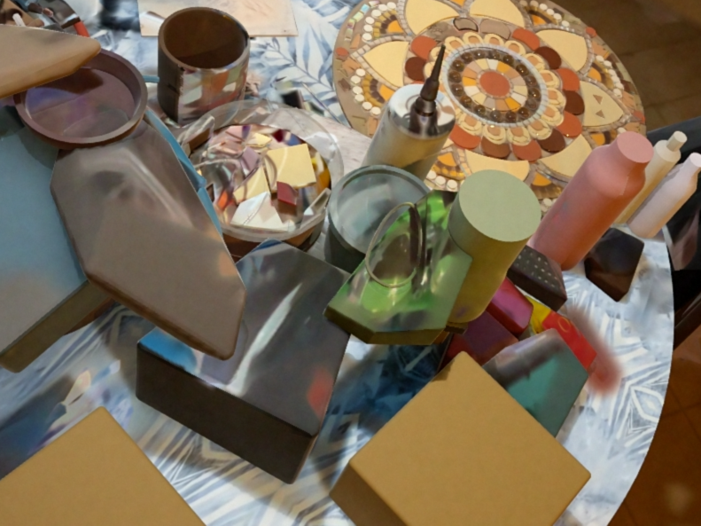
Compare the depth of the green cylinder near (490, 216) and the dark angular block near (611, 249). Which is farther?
The dark angular block
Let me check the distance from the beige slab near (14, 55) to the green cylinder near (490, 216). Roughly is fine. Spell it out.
Forty-eight centimetres
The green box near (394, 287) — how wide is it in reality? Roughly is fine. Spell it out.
Ten centimetres
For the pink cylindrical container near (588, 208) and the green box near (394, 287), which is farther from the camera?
The pink cylindrical container
